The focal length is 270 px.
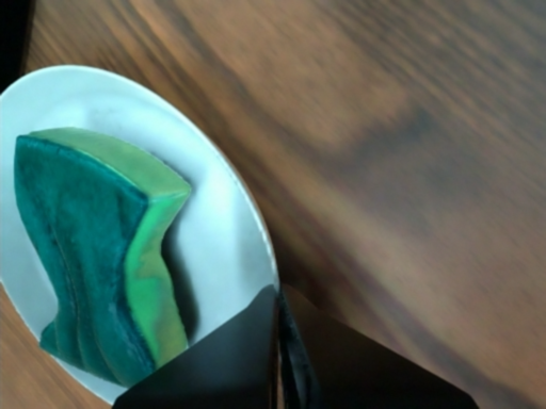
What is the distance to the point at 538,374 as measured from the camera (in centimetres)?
10.3

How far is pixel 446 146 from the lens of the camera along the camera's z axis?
95mm

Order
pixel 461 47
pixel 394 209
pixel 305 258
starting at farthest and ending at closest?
1. pixel 305 258
2. pixel 394 209
3. pixel 461 47

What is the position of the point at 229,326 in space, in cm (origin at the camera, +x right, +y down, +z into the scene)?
(-1.0, 2.8, 6.1)

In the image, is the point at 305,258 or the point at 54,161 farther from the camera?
the point at 305,258

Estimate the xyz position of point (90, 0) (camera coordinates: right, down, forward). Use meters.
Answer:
(-0.094, -0.105, 0.138)

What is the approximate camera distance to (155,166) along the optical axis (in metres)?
0.105

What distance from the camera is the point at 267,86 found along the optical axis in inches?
4.50

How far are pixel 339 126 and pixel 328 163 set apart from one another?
0.051 feet

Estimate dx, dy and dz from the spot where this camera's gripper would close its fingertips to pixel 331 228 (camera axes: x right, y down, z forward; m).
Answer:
(0.024, -0.029, 0.008)

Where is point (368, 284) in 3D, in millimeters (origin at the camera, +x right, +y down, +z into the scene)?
(43, 36, 120)

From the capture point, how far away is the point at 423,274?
11.0 centimetres

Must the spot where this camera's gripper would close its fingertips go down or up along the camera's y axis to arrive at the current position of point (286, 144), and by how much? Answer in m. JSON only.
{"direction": "up", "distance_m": 0.066}

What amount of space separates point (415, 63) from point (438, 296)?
90 mm

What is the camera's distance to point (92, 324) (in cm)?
11.9

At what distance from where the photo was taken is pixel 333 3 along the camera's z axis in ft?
0.318

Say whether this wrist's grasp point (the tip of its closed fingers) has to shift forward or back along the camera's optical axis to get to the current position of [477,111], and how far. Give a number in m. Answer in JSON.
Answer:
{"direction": "back", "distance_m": 0.023}

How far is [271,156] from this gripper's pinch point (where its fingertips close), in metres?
0.062

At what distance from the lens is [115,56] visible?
0.464 feet

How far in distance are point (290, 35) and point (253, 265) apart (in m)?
0.097

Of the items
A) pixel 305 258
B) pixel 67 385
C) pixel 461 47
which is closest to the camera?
pixel 461 47

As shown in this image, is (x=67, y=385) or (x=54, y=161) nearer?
(x=54, y=161)

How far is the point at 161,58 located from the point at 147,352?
0.451 ft

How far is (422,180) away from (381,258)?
0.036 meters

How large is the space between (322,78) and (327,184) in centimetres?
4.3

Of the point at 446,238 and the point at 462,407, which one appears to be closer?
the point at 462,407

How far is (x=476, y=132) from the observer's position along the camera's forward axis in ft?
0.297
